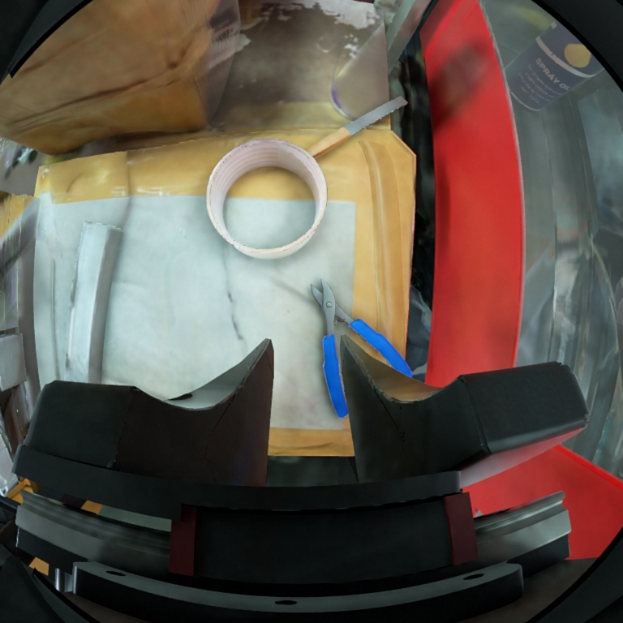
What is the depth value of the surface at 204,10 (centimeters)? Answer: 13.1 centimeters.
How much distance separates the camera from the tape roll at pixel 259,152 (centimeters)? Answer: 22.0 centimeters.
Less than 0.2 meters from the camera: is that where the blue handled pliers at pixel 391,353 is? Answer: No.
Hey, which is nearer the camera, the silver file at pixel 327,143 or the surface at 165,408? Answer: The surface at 165,408.
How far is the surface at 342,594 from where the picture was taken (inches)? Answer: 0.9 inches.
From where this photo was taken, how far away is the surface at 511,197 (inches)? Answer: 6.6 inches.
